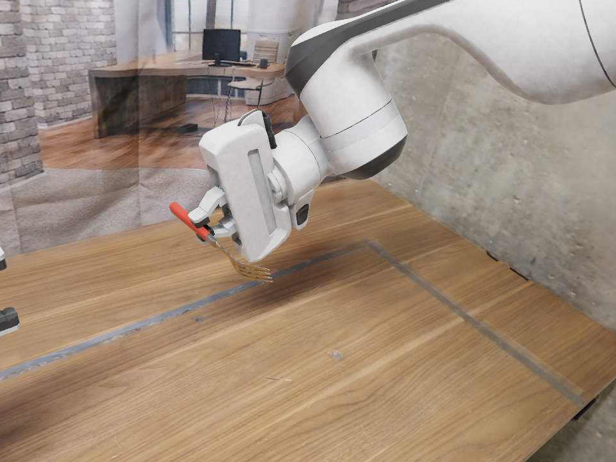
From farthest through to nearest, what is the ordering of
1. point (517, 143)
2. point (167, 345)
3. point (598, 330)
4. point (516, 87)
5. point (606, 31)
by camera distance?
point (517, 143)
point (598, 330)
point (167, 345)
point (516, 87)
point (606, 31)

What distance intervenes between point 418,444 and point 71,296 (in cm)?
58.3

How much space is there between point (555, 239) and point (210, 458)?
0.747 meters

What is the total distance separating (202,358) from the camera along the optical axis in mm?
705

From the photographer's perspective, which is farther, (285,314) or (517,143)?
(517,143)

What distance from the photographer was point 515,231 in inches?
39.15

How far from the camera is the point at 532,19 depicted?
1.241 ft

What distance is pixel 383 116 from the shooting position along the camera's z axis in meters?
0.533

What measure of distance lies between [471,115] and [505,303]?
1.321ft

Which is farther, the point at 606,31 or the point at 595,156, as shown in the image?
the point at 595,156

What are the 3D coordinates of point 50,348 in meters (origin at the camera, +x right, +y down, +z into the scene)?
(-0.375, 0.171, 0.682)

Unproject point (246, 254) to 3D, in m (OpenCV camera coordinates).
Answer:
(-0.082, 0.032, 0.629)

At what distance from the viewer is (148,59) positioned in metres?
0.835

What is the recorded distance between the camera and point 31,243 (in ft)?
2.877

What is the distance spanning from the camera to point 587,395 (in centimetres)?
74.4

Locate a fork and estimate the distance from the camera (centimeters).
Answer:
(181, 213), 57.6 centimeters

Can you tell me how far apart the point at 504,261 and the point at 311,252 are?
0.426 metres

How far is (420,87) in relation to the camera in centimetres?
111.0
